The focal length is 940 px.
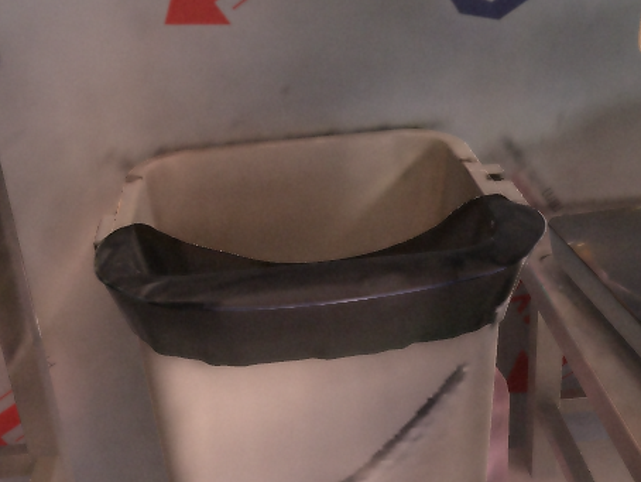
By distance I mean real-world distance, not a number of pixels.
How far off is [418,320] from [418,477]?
216mm

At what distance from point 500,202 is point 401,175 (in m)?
0.274

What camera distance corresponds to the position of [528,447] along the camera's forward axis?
1.408 meters

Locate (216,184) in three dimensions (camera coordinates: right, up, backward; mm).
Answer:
(-134, 73, -1215)

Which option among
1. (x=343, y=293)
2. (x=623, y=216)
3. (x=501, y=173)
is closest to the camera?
(x=343, y=293)

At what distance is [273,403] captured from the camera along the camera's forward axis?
937 mm

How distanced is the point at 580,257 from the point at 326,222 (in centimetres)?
34.6

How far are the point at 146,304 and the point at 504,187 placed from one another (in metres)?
0.417

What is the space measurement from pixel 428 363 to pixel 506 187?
224 millimetres

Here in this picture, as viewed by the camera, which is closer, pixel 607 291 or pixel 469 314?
pixel 469 314

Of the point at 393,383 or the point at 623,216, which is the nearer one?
the point at 393,383

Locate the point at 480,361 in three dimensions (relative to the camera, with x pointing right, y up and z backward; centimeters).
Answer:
(16.2, -12.1, -94.7)

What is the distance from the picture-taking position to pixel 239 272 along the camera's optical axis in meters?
0.870

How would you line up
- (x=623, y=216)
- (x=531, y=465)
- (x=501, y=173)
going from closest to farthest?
1. (x=501, y=173)
2. (x=623, y=216)
3. (x=531, y=465)

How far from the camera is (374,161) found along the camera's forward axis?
1.223m

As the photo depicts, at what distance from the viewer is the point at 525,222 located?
92.6 cm

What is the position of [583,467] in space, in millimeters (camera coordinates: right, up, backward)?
(343, -294, -1222)

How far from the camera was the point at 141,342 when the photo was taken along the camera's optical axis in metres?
0.928

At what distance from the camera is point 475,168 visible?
108.0 cm

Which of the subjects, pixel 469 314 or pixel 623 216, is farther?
pixel 623 216

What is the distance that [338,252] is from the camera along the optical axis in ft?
4.136

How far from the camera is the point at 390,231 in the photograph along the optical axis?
1257mm

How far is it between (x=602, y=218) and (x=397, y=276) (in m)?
0.400
